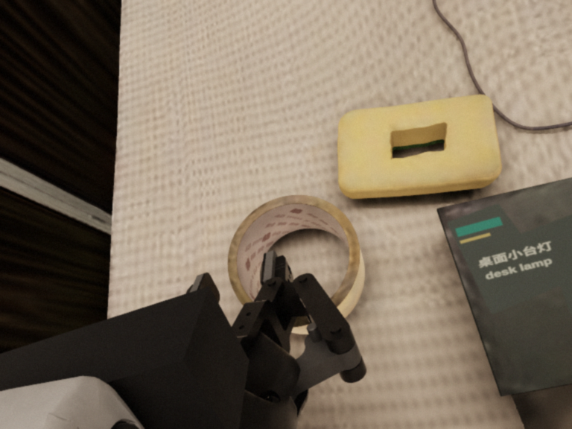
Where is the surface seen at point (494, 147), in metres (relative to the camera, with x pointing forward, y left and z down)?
(0.280, -0.145, -0.046)

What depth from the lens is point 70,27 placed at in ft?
2.343

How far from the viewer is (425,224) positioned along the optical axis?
307 millimetres

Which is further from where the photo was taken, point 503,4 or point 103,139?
point 103,139

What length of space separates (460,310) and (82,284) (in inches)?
27.56

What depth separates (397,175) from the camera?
0.292m

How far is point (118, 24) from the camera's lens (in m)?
0.809

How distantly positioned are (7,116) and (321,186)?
0.609 meters

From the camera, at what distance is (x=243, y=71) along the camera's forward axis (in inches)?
15.94

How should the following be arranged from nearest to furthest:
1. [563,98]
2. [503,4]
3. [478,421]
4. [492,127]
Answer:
[478,421], [492,127], [563,98], [503,4]

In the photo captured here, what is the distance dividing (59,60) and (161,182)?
0.489m

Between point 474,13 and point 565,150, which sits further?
point 474,13

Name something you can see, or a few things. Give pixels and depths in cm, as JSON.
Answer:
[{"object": "yellow sponge", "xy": [357, 173], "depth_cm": 30.0}, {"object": "mouse cable", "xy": [474, 80], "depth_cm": 33.2}, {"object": "yellow tape roll", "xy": [249, 239], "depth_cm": 29.2}]

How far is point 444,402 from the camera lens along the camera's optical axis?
0.264 m

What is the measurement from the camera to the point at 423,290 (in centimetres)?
29.1

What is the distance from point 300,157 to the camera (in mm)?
354

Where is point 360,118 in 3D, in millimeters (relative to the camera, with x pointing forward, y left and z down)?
(316, -58, -75)
